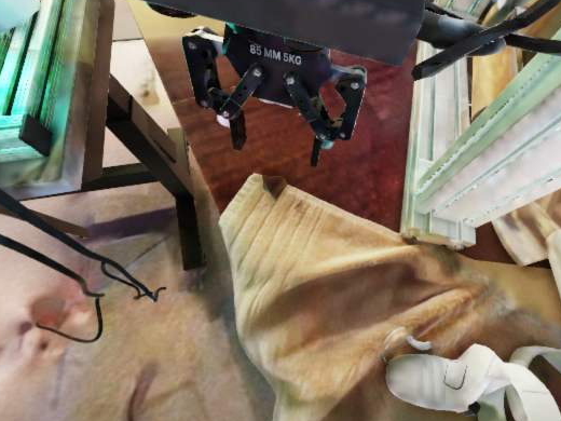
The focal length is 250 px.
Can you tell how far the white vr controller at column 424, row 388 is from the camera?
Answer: 20.4cm.
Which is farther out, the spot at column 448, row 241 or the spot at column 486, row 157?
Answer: The spot at column 448, row 241.
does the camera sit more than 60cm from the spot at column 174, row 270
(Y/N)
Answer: Y.
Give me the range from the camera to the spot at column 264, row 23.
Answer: 9.1cm.
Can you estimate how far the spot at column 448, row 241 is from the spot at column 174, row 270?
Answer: 102.9cm.
